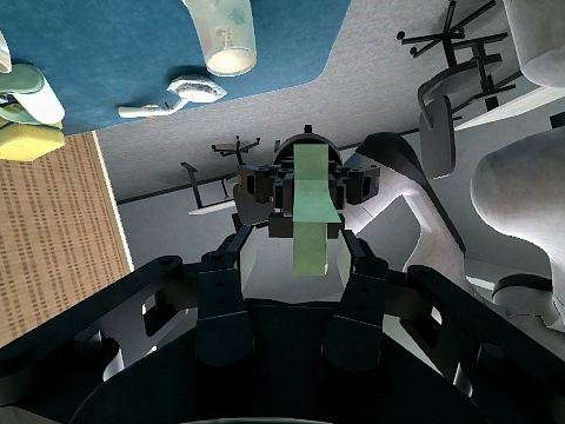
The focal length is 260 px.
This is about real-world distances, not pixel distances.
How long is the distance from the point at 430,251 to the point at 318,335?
0.42 metres

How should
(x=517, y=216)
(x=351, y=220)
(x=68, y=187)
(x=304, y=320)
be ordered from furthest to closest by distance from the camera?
(x=68, y=187) → (x=351, y=220) → (x=517, y=216) → (x=304, y=320)

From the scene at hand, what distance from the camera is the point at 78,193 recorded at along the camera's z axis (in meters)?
1.08

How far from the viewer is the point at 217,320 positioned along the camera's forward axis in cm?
6.4

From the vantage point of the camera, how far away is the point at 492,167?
10.36 inches

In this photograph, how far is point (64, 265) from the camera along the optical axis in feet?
3.17

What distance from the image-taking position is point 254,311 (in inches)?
3.14

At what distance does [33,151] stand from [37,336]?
62.6cm

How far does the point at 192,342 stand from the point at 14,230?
111.1cm

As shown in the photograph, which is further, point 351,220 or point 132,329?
point 351,220

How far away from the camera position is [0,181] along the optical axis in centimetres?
85.9

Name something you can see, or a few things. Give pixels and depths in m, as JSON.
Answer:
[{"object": "yellow sponge", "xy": [34, 145], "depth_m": 0.508}, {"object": "pale green block", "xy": [305, 246], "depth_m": 0.153}, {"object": "pot brush", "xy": [193, 91], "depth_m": 0.495}]

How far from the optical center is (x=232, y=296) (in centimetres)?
7.7

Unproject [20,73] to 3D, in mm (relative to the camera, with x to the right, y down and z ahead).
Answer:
(-354, -189, 389)

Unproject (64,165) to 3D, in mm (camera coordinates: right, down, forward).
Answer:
(-812, -175, 1058)

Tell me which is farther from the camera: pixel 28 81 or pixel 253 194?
pixel 28 81

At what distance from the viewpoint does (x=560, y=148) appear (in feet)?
0.74

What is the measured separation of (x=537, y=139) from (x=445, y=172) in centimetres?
177.4
